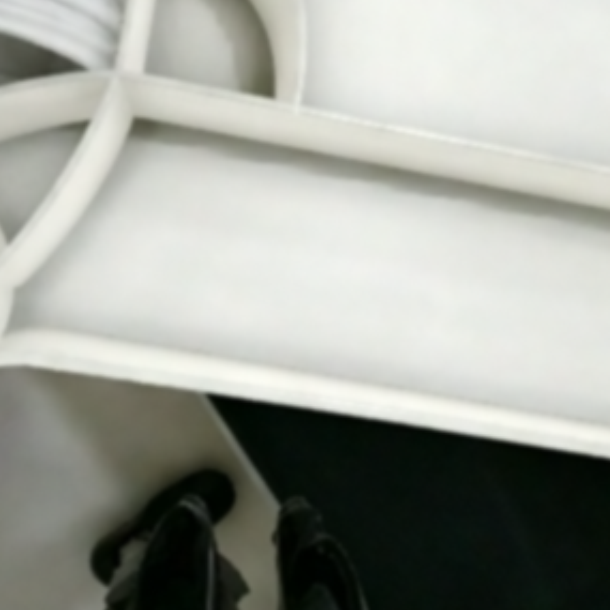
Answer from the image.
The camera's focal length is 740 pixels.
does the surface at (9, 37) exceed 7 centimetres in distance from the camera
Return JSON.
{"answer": true}
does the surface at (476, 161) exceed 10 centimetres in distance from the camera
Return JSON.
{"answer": true}
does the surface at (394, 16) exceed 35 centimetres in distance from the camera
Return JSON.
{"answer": false}
